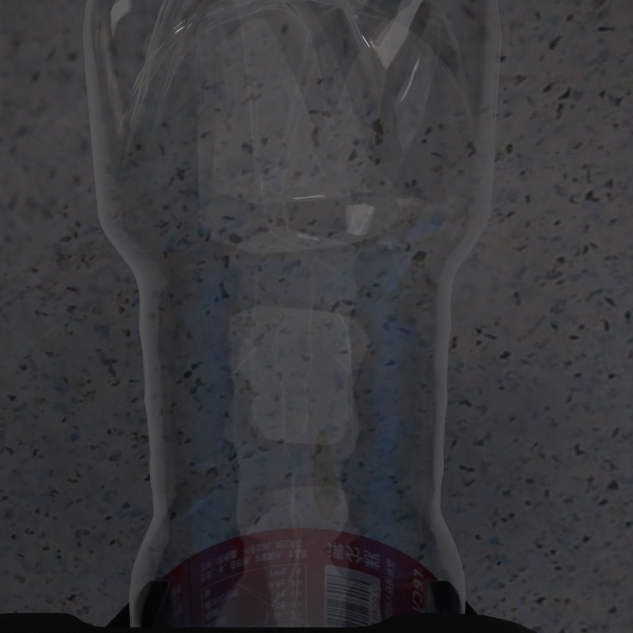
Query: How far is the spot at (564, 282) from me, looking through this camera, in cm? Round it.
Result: 20 centimeters
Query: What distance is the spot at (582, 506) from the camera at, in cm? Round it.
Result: 23 centimeters
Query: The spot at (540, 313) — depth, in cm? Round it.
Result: 21 centimeters
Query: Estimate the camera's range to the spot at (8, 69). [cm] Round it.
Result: 18 centimeters
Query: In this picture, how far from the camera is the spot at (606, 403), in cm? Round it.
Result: 22 centimeters
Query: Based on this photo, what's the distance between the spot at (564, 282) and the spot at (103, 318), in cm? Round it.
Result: 13 centimeters
